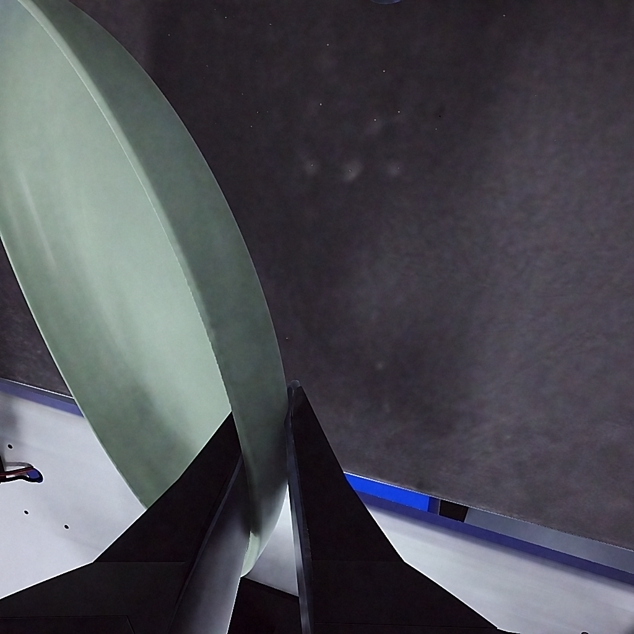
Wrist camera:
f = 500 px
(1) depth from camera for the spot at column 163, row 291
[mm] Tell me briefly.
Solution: The estimated depth of the spot at column 163, row 291 from the camera is 172 mm.
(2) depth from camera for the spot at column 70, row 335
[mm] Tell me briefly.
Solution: The estimated depth of the spot at column 70, row 335 from the camera is 252 mm.
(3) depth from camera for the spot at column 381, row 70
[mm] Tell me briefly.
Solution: The estimated depth of the spot at column 381, row 70 from the camera is 249 mm.
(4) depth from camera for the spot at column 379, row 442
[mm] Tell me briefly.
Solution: The estimated depth of the spot at column 379, row 442 from the camera is 351 mm.
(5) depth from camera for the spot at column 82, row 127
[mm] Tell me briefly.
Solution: The estimated depth of the spot at column 82, row 127 from the camera is 170 mm.
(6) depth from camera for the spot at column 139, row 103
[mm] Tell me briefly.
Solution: The estimated depth of the spot at column 139, row 103 from the camera is 97 mm.
